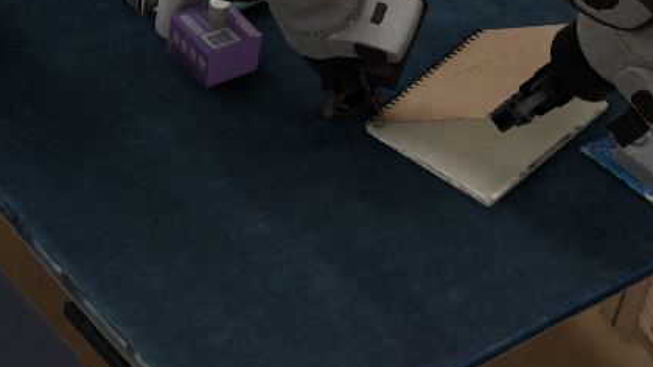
Looking through the camera, the purple pack at (185, 41) is about 6.9 feet away.
The surface at (42, 160) has a depth from the camera of 6.6 feet.
The camera is separated from the surface at (538, 226) by 6.7 feet.
Looking at the surface at (188, 356) and the surface at (616, 300), what sits nearer the lens is the surface at (188, 356).
The distance from the surface at (42, 160) to the purple pack at (185, 41) is 0.7 feet.
The surface at (215, 338) lies at roughly 6.1 feet from the camera.
The distance from the camera to the surface at (118, 327) comes out to 6.1 feet.
